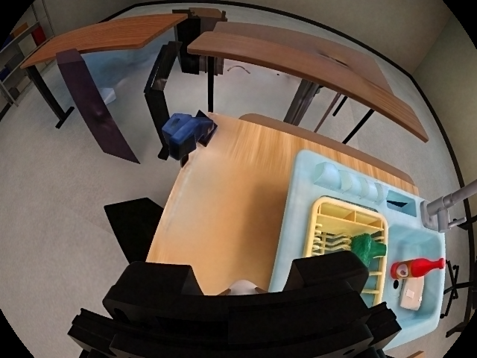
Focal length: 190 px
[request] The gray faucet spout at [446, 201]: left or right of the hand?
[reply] right
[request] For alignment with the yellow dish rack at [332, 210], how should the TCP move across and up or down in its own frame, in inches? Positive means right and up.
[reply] (4.8, 1.1)
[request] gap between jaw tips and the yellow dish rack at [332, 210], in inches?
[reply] 6.0
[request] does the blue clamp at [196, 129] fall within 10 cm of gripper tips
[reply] No
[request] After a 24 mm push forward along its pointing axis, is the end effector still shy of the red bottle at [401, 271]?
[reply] Yes
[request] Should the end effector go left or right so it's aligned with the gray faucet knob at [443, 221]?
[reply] right
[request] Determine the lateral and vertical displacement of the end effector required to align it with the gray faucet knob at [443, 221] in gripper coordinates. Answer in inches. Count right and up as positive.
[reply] (13.6, 0.5)
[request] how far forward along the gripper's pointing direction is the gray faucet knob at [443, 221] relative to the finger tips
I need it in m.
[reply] 0.032
